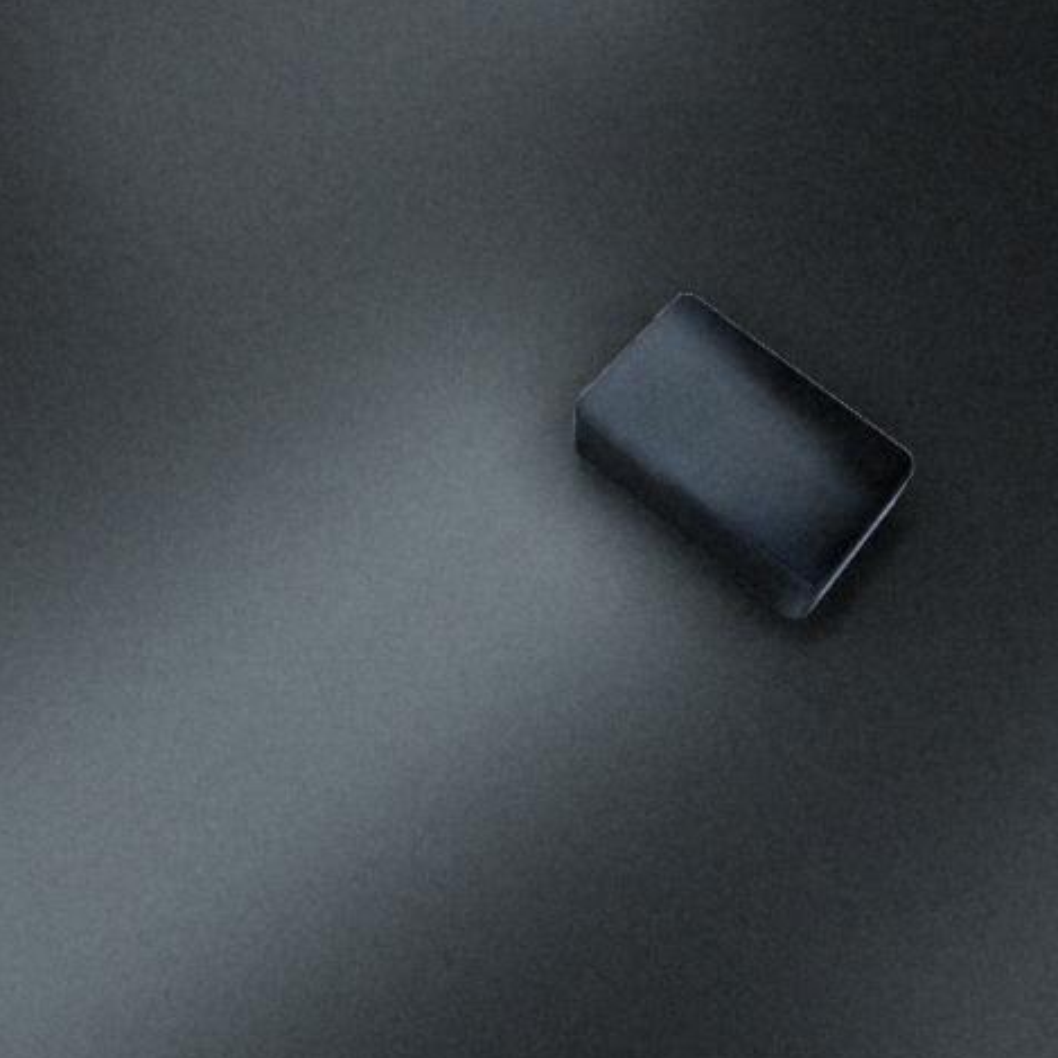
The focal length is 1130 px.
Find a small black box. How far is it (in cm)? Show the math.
Location: (736, 431)
Endpoints: (618, 356), (861, 545)
Size in pixels = sqrt((861 - 618)**2 + (545 - 356)**2) = 308 px
True size ~ 4.7 cm
Distance from the camera = focal length * true size / size in pixels = 1130 * 4.7 / 308 = 17.2 cm
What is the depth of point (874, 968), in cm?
16.0
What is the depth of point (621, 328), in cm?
19.6
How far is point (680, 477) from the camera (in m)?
0.17
